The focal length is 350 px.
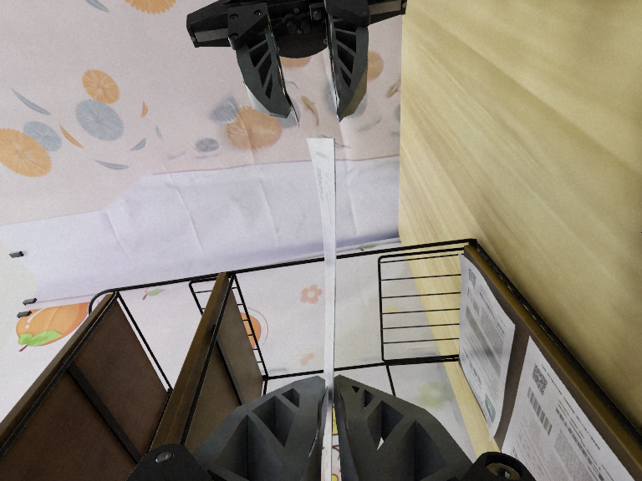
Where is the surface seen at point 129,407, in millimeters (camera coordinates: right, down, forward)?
(-223, 195, 413)

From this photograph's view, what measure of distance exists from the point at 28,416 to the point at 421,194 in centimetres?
56.6

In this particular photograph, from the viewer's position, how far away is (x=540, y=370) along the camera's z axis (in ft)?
0.87

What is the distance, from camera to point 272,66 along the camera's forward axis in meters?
0.21

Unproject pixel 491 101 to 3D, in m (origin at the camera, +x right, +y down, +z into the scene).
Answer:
(0.154, -0.125, 0.318)

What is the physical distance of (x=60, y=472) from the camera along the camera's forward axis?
1.011 ft

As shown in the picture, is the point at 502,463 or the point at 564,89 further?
the point at 564,89

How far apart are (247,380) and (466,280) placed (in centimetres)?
28.1

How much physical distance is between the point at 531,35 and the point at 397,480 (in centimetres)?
29.3

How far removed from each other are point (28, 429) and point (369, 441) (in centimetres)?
34.1

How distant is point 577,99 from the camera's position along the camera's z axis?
21.3 centimetres

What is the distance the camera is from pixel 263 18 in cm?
21.9

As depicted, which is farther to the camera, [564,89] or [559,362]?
[559,362]

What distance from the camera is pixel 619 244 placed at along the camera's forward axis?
0.20 meters

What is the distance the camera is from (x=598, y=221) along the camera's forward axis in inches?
8.27

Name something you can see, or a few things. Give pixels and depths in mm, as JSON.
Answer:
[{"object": "rack", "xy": [107, 427], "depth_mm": 372}, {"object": "white seed packet", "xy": [318, 158], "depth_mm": 163}]

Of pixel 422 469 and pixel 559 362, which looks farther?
pixel 559 362

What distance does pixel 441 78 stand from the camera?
0.43 meters
